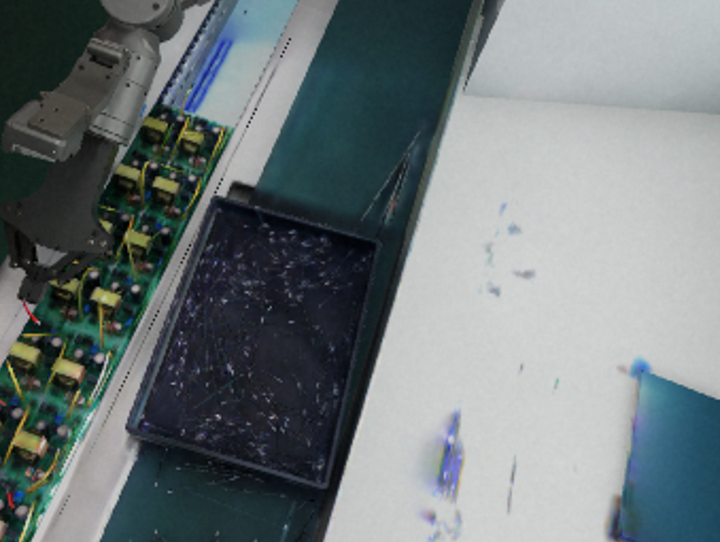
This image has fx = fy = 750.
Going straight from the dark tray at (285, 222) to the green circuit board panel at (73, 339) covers 8.7 inches.
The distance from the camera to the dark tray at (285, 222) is 28.3 inches.
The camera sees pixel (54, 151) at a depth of 18.1 inches.
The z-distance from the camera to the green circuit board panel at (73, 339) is 26.4 inches.
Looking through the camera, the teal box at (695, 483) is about 30.7 inches away.
